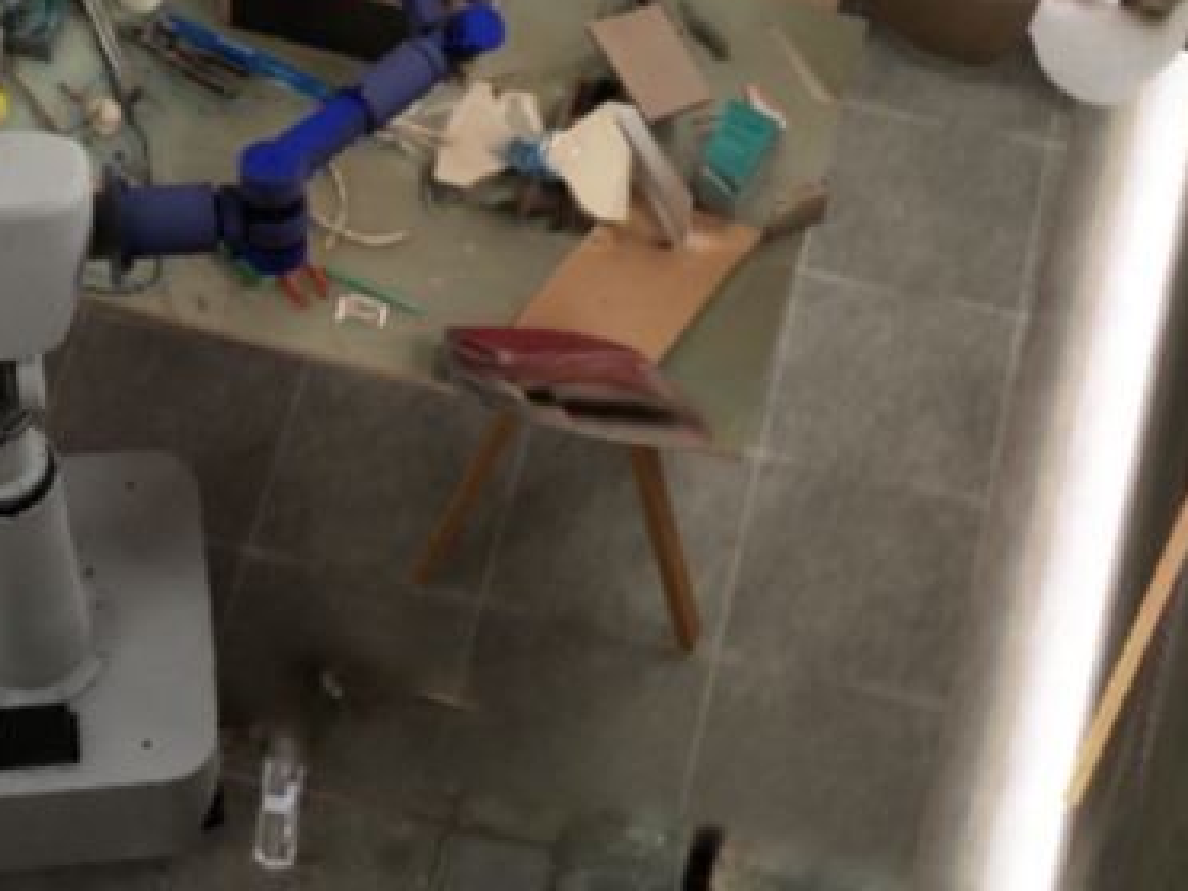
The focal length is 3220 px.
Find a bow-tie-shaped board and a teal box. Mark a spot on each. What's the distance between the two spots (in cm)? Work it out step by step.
Bow-tie-shaped board: at (474, 132), depth: about 468.6 cm
Teal box: at (732, 183), depth: about 460.1 cm
Gap across the image: about 38.3 cm
Depth gap = 468.6 - 460.1 = 8.5 cm
Total distance = sqrt(gap across the image^2 + depth gap^2) = sqrt(38.3^2 + 8.5^2) = 39.2 cm
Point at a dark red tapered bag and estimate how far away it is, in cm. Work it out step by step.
Location: (627, 388)
Opposite edges: (447, 349), (699, 412)
Size in pixels = sqrt((699 - 447)^2 + (412 - 349)^2) = 260 px
Real size: about 36.2 cm
Depth = focal length * real size / size in pixels = 3220 * 36.2 / 260 = 448.3 cm
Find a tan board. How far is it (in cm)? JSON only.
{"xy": [633, 62], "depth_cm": 470.6}
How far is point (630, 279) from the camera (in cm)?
461.0
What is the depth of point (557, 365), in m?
4.480
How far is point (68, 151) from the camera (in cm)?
412.6
